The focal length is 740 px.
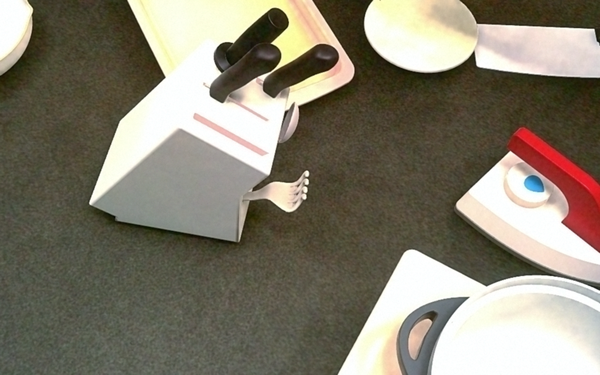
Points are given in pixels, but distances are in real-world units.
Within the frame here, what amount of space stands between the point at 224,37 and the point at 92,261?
8.91 inches

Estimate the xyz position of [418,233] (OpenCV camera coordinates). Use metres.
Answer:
(0.089, 0.034, 0.555)

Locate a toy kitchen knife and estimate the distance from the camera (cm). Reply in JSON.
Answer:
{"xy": [263, 60], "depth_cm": 40.7}

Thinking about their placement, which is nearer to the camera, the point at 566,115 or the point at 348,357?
the point at 348,357

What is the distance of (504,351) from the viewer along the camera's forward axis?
1.289 ft

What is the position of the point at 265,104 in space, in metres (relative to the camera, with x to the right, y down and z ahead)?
(-0.022, -0.052, 0.469)

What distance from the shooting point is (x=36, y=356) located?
492 millimetres

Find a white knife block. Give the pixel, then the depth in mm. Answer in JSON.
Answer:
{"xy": [153, 178], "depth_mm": 480}

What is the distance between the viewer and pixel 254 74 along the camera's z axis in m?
0.418

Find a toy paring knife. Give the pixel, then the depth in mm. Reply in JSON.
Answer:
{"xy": [303, 69], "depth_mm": 444}

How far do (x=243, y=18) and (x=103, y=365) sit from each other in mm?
320

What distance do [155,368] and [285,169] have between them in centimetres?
17.9

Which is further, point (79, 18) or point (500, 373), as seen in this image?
point (79, 18)

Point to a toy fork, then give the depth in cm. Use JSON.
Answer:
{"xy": [277, 191], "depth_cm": 48.8}

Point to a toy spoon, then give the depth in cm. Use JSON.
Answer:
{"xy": [289, 130], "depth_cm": 48.3}

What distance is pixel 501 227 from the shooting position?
0.540 metres

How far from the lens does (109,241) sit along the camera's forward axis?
0.537m

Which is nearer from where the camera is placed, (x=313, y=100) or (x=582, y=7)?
(x=313, y=100)

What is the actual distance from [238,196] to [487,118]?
0.243 m

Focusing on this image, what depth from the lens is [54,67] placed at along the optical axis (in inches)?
24.18

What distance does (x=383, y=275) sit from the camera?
1.758ft

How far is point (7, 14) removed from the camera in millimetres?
632
